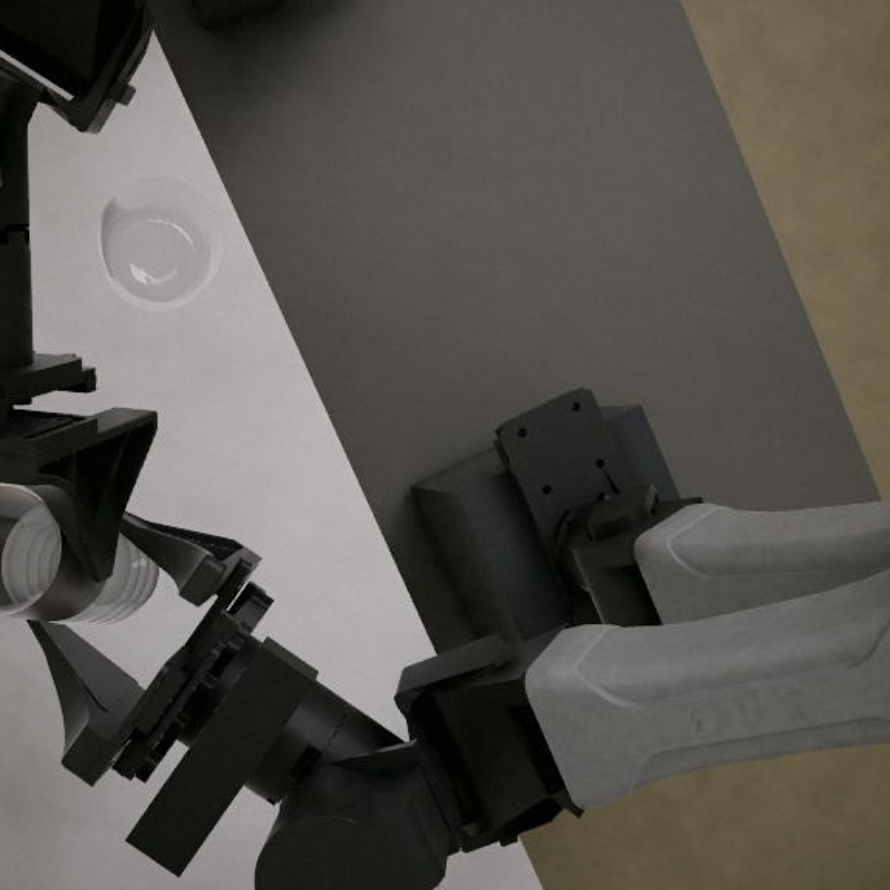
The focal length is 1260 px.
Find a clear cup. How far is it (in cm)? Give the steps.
Location: (147, 217)
Endpoints: (140, 180), (182, 304)
Size in the image = √((182 − 140)² + (304 − 180)²) = 131 px
Real size ≈ 7.3 cm
Distance = focal length × real size ÷ size in the image = 1260 × 7.3 ÷ 131 = 70.2 cm
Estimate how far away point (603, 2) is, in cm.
97.8
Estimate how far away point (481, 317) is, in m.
0.956
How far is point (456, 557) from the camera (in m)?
0.897
